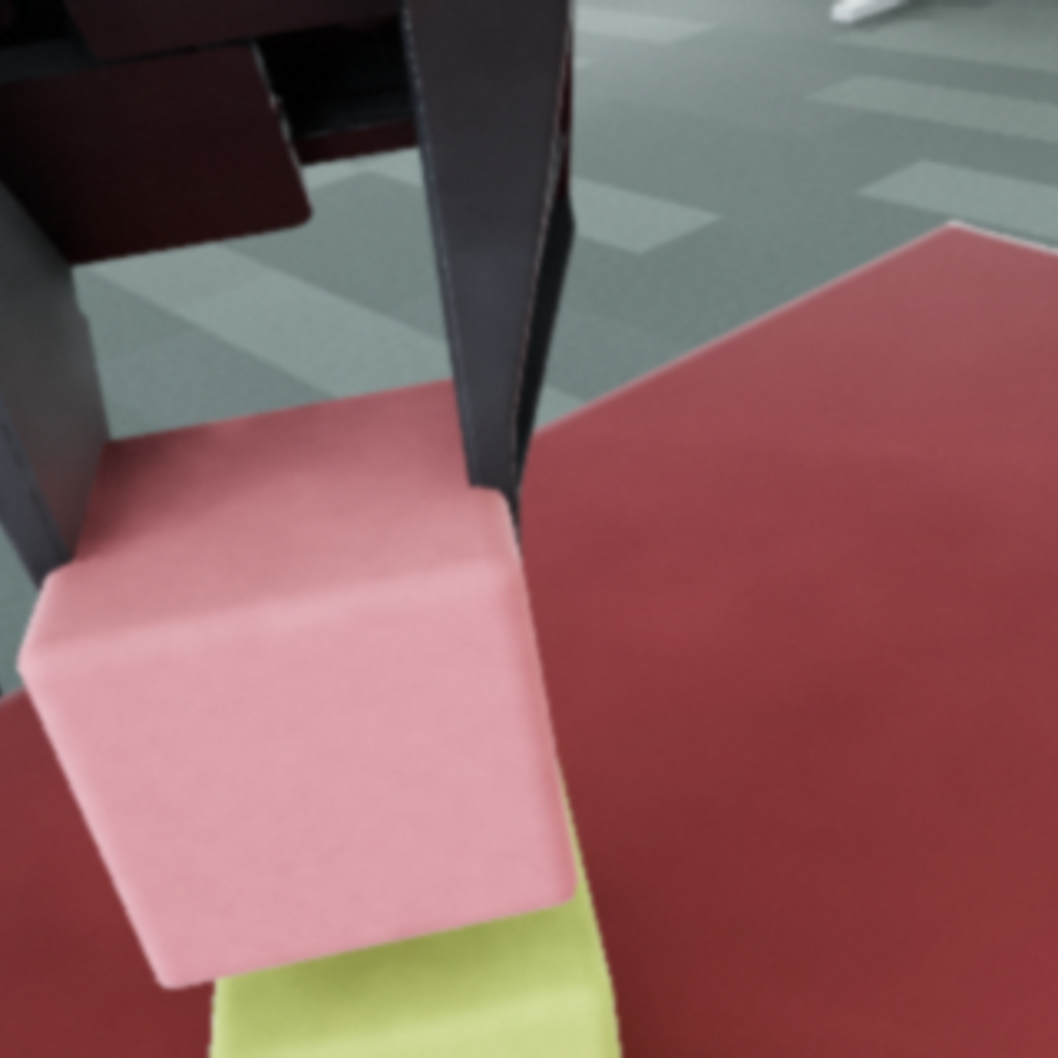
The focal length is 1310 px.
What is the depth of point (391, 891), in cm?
18.3
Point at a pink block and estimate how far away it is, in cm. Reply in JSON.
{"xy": [180, 672], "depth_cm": 15.9}
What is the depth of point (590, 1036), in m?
0.202
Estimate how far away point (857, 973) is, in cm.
26.8
